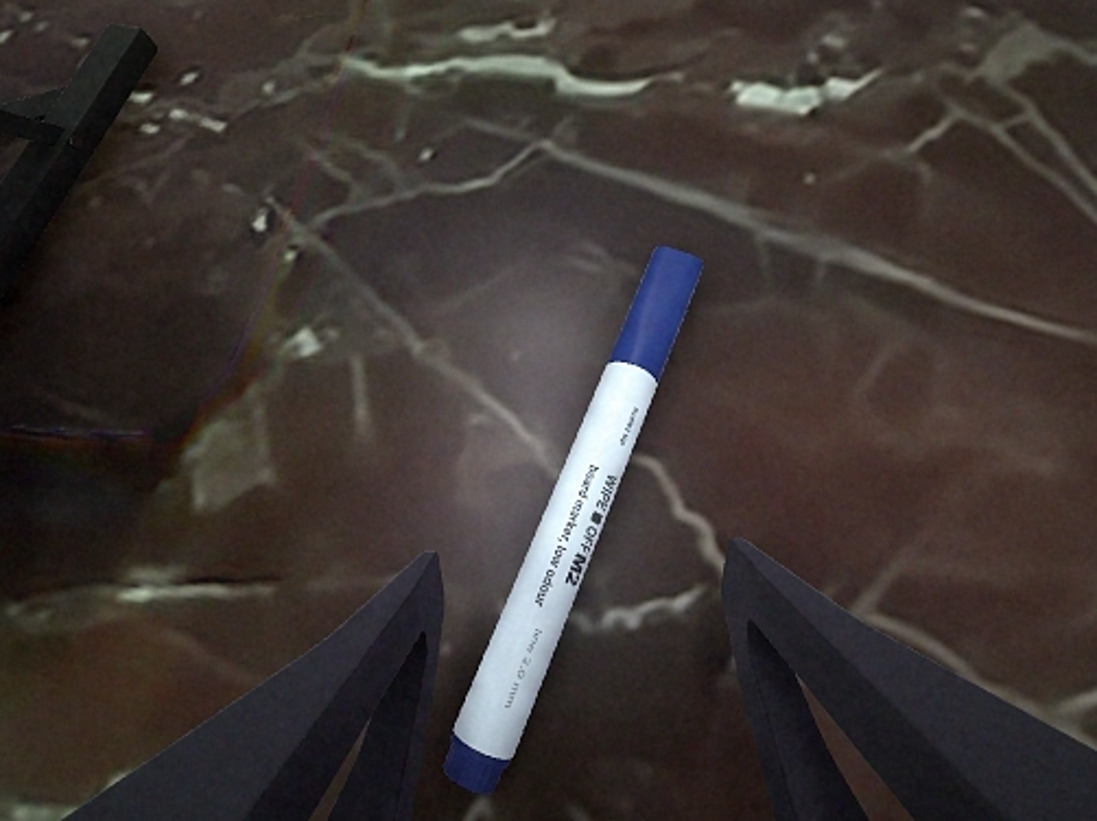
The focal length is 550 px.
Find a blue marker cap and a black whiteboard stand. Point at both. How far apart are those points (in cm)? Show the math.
Blue marker cap: pixel (641, 328), depth ≈ 15.6 cm
Black whiteboard stand: pixel (95, 105), depth ≈ 19.3 cm
Difference across the image ≈ 20.3 cm
Depth difference = 19.3 − 15.6 = 3.7 cm
Straight-line distance = √(difference across the image² + depth difference²) = √(20.3² + 3.7²) = 20.6 cm
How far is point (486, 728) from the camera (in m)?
0.126
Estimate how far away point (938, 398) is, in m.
0.165
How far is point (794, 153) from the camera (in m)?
0.193
